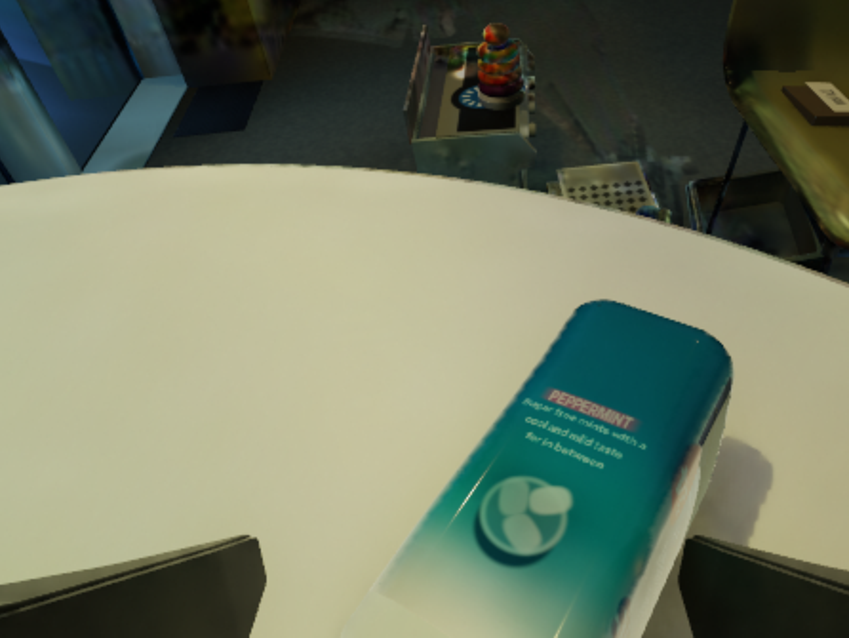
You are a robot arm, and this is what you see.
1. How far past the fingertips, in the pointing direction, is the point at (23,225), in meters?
0.199 m ahead.
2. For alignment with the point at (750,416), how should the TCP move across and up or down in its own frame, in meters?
It's 0.079 m to the right and 0.027 m down.
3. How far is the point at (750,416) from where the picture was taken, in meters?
0.201 m.
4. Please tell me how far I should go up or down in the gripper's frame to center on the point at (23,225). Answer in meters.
The gripper should go 0.023 m down.
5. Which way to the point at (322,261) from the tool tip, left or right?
Left, I think.
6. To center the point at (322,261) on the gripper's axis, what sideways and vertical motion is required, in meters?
In the tool frame, pointing the fingers straight at the point at (322,261) calls for a shift of 0.060 m to the left and 0.019 m down.
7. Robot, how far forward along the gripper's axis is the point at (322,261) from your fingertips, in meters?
Around 0.156 m forward.
